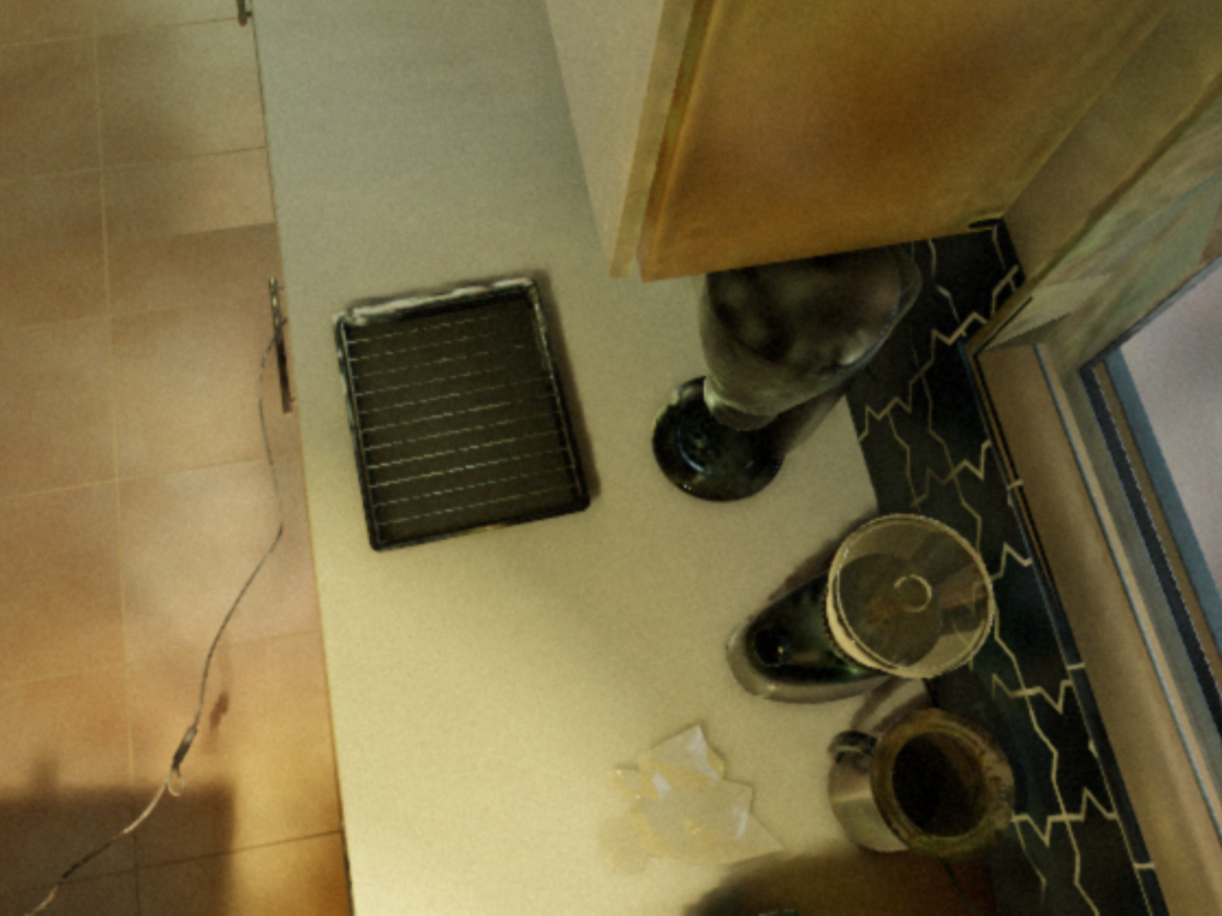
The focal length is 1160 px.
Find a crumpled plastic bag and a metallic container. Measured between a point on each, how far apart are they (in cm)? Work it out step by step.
Crumpled plastic bag: pixel (659, 807), depth ≈ 119.0 cm
Metallic container: pixel (884, 783), depth ≈ 104.8 cm
Gap across the image ≈ 20.4 cm
Depth gap = 119.0 - 104.8 = 14.2 cm
Distance = √(gap across the image² + depth gap²) = √(20.4² + 14.2²) = 24.9 cm
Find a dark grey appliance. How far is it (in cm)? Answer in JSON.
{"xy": [777, 329], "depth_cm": 94.6}
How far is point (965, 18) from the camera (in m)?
0.684
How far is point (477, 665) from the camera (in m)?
1.250
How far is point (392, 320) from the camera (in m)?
1.391
